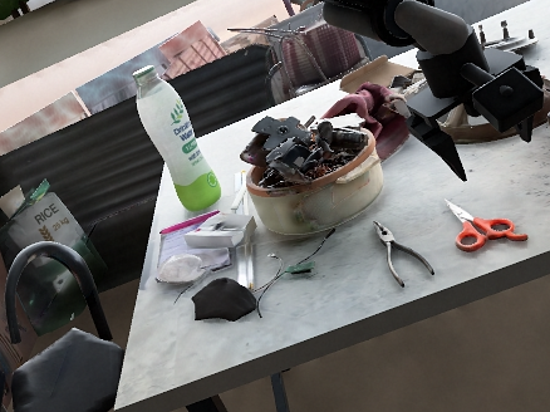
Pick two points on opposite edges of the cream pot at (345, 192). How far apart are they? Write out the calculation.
True span: about 19.0 cm
Edge pixels: (256, 209), (380, 166)
Span in pixels = sqrt((380 - 256)^2 + (209 - 166)^2) = 131 px
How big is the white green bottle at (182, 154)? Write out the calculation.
True span: about 24.7 cm
Edge pixels: (146, 80), (208, 207)
Span in pixels = sqrt((208 - 146)^2 + (207 - 80)^2) = 141 px
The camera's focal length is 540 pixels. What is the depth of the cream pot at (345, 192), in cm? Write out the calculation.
Depth = focal length * true span / span in pixels = 540 * 19.0 / 131 = 78.3 cm
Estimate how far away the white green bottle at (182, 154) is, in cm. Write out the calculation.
Depth = focal length * true span / span in pixels = 540 * 24.7 / 141 = 94.6 cm
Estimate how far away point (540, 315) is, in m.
1.50
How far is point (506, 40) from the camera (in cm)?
112.2
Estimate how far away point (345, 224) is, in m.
0.77
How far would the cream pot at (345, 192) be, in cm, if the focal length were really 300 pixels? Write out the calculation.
Depth = focal length * true span / span in pixels = 300 * 19.0 / 131 = 43.5 cm
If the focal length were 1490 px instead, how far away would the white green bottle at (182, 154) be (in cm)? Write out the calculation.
Depth = focal length * true span / span in pixels = 1490 * 24.7 / 141 = 261.0 cm
